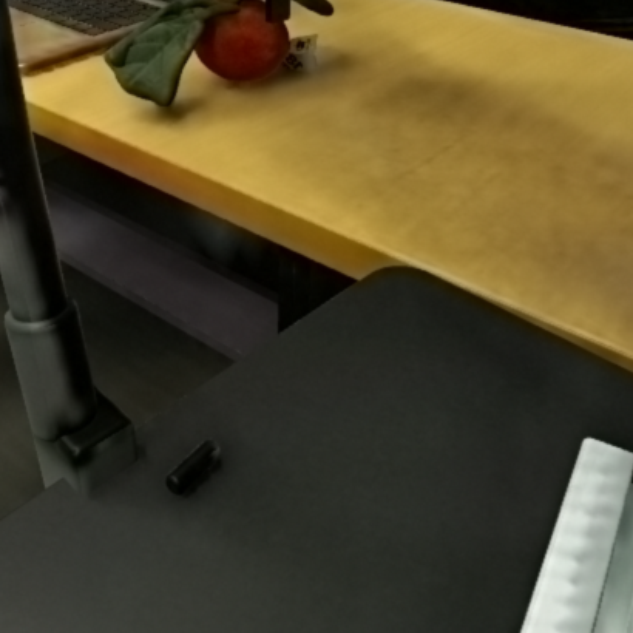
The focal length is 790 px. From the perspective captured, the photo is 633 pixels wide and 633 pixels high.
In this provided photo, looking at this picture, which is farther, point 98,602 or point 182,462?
point 182,462

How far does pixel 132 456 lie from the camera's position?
1.005 feet

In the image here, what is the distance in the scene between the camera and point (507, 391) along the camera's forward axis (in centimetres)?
35.0

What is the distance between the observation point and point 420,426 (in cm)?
33.2

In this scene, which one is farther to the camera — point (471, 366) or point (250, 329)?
point (250, 329)

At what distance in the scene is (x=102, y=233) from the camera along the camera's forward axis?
5.778 ft

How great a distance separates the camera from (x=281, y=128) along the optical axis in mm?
578

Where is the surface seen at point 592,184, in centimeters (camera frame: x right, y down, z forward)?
(17.9, -8.7, 52.8)

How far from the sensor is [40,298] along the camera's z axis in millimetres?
264

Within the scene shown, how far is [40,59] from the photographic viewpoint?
0.65m

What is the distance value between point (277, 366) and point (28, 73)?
43.9 cm

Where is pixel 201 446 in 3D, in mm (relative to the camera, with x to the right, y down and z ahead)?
(-44, 50, 306)

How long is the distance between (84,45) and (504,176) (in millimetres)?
392

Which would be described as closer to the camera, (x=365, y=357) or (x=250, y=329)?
(x=365, y=357)

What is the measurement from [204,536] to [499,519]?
0.11m

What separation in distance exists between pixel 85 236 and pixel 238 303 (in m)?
0.43

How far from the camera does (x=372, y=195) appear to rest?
50.5 centimetres
